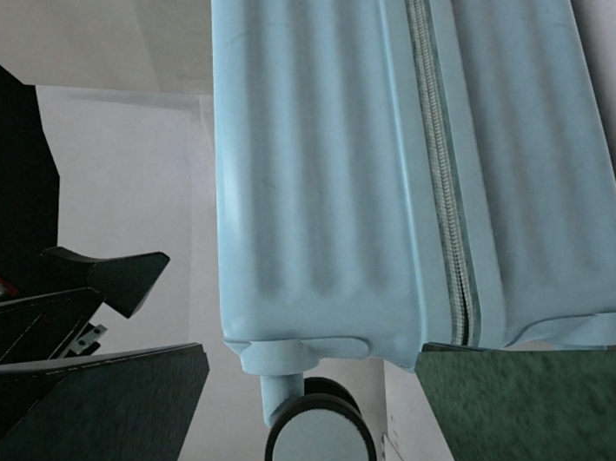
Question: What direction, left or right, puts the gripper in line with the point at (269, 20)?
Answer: left

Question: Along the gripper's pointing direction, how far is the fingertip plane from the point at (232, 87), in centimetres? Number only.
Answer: 12.7

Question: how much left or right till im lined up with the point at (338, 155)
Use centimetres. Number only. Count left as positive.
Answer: -2.0

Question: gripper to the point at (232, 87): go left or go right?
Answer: left

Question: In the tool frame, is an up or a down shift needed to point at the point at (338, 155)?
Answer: up

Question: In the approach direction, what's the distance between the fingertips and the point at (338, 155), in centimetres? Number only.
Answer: 10.3

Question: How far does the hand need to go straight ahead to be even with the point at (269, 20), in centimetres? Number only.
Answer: 15.5

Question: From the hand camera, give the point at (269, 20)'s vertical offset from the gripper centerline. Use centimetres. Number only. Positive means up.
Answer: +10.3

